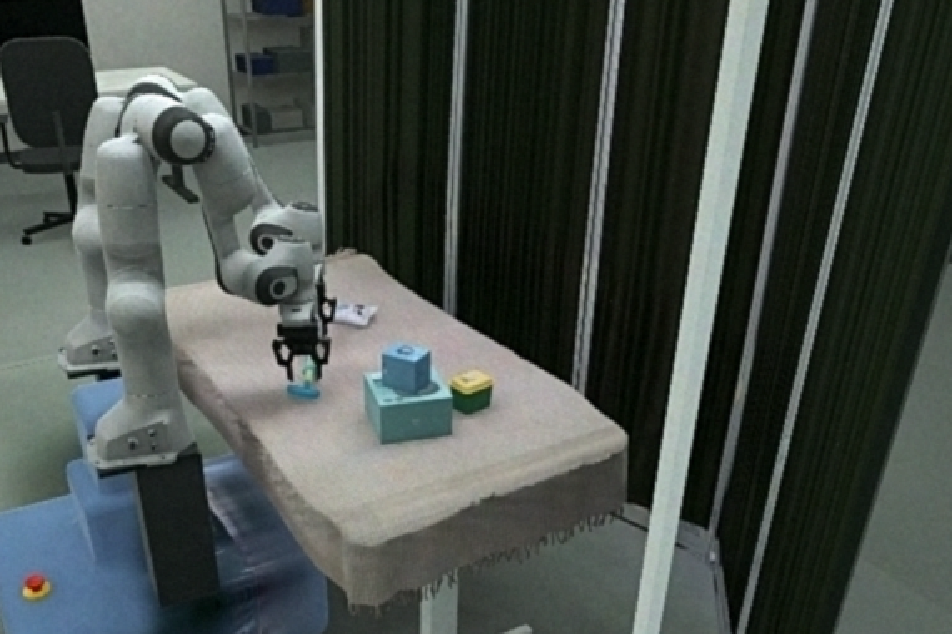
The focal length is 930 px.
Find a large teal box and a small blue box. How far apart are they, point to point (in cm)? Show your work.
Large teal box: at (435, 399), depth ≈ 198.8 cm
Small blue box: at (405, 364), depth ≈ 197.8 cm
Difference in the image plane ≈ 9.8 cm
Depth difference = 198.8 - 197.8 = 1.0 cm
Total distance = sqrt(difference in the image plane^2 + depth difference^2) = sqrt(9.8^2 + 1.0^2) = 9.9 cm
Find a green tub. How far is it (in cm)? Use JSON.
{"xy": [465, 399], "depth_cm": 210.3}
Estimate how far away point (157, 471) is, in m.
1.959
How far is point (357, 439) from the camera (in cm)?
203.0
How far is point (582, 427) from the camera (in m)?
2.078
